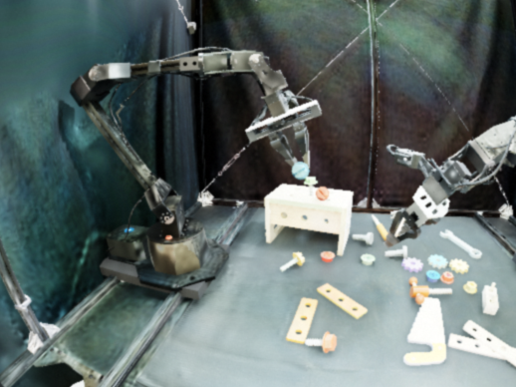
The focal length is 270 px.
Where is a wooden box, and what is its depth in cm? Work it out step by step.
Pixel: (279, 202)
Opposite edges: (265, 214), (349, 224)
Size in pixels = √((349 − 265)² + (224 − 214)²) = 85 px
Actual size ≈ 21.4 cm
Distance = focal length × actual size / size in pixels = 270 × 21.4 / 85 = 68.0 cm
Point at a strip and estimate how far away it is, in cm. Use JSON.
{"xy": [301, 328], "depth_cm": 40.5}
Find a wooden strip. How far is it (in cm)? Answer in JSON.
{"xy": [483, 350], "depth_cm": 26.8}
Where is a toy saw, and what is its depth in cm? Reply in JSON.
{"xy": [422, 325], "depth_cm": 36.2}
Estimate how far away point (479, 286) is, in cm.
42.0
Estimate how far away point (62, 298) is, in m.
0.400
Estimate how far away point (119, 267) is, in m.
0.543
